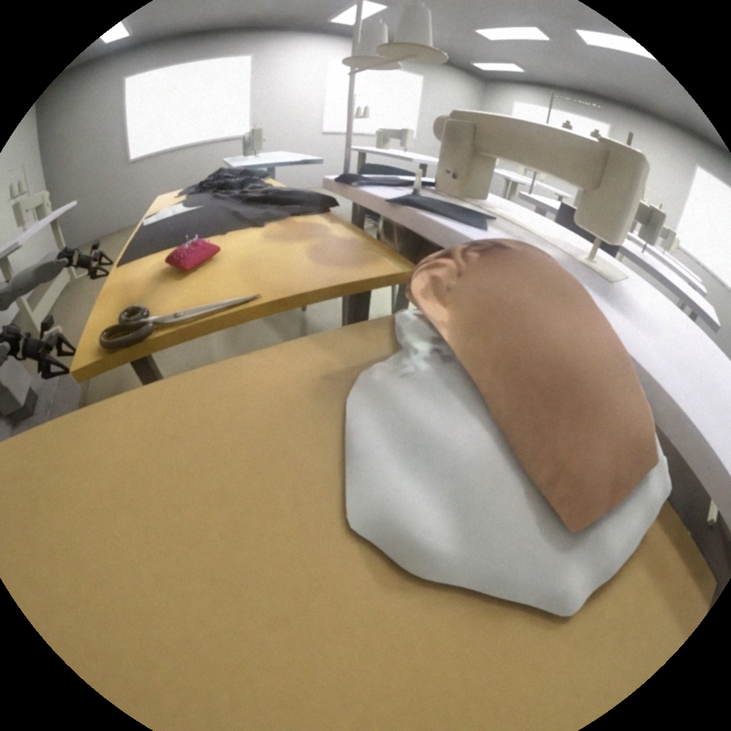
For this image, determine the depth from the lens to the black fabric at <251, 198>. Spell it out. Seven hundred fifty-five millimetres
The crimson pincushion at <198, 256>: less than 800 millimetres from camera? Yes
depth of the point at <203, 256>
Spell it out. Four hundred forty millimetres
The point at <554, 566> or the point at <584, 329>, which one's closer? The point at <554, 566>
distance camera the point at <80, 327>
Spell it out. One thousand three hundred sixty-four millimetres
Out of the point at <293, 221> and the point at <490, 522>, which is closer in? The point at <490, 522>
